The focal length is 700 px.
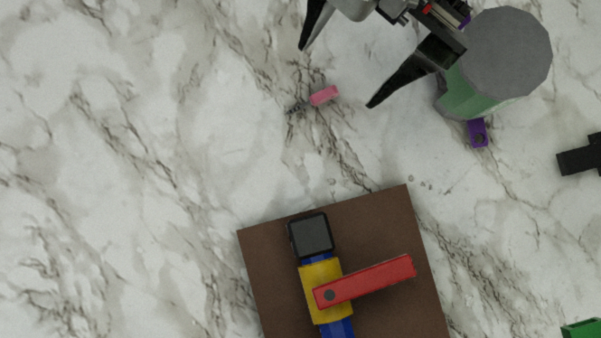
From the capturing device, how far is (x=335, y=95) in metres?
0.629

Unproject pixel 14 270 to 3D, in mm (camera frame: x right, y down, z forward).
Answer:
(-253, 90, 620)

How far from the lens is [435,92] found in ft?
2.126

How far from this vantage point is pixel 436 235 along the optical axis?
2.091 feet

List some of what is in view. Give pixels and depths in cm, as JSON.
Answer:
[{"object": "key", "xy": [323, 96], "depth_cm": 61.8}, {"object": "tin", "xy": [511, 62], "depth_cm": 52.9}]

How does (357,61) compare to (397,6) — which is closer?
(397,6)

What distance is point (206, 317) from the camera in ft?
2.045

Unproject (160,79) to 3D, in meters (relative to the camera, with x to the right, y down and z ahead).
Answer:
(-0.127, -0.082, 0.639)

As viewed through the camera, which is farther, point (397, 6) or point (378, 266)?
point (378, 266)

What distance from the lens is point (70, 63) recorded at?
2.089 ft

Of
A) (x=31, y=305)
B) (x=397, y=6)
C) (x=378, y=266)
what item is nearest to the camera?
(x=397, y=6)

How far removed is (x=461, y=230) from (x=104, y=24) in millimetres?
375

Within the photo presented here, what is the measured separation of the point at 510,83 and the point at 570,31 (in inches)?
6.87

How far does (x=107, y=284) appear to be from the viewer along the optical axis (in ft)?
2.042

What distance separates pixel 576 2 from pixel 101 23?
0.442 m

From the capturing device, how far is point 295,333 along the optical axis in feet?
1.986

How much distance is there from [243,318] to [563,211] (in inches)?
12.08

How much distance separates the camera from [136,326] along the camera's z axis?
62.0 centimetres
